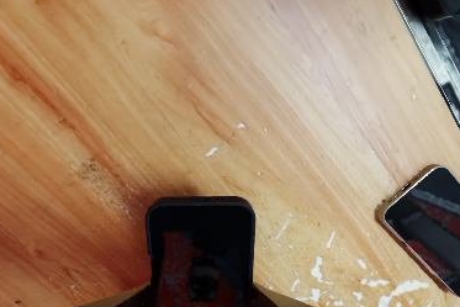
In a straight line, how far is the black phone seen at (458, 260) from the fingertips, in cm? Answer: 25.8
